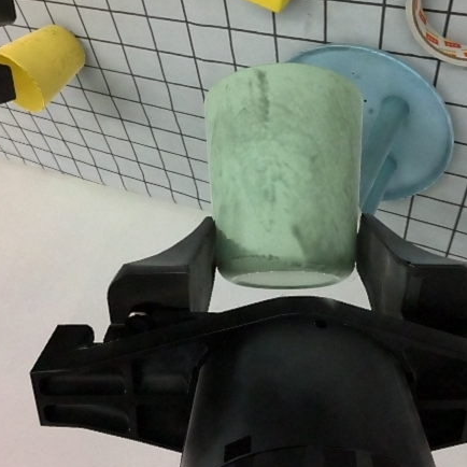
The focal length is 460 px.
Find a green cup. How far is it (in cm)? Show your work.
Position in the image: (268, 142)
Edge pixels: (283, 62), (283, 289)
Span in the image = 289 - 62 = 227 px
True span ≈ 9.7 cm
Depth = focal length × true span / span in the image = 460 × 9.7 / 227 = 19.7 cm
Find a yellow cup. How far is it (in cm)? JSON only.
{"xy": [60, 52], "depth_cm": 50.8}
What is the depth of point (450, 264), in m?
0.137
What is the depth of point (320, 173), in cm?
18.0
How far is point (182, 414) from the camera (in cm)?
13.3
